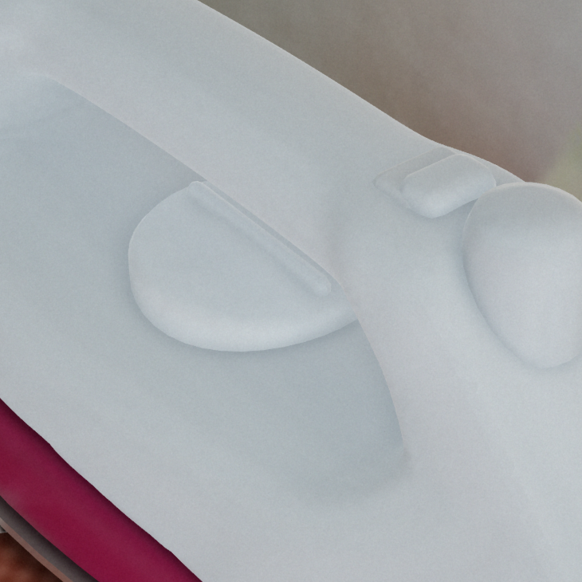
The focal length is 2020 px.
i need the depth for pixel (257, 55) 0.369 m
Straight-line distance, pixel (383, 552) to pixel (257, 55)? 0.095 m
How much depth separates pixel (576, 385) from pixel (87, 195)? 0.090 m
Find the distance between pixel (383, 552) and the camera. 0.336 m
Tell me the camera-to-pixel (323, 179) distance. 0.341 m
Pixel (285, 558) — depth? 0.349 m
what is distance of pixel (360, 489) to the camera 0.342 m
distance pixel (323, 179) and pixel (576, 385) 0.055 m
